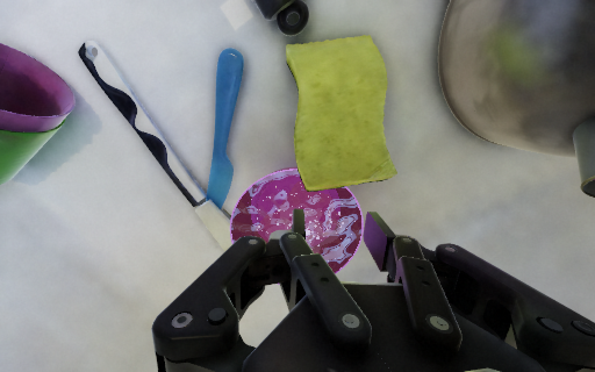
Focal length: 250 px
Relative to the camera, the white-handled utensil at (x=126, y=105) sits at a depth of 22 centimeters.
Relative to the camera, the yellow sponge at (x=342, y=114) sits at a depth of 19 centimeters.
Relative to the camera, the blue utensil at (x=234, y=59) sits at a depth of 21 centimeters.
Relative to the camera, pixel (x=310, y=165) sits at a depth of 19 centimeters.
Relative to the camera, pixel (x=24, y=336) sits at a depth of 21 centimeters.
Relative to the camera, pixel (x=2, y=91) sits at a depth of 21 centimeters.
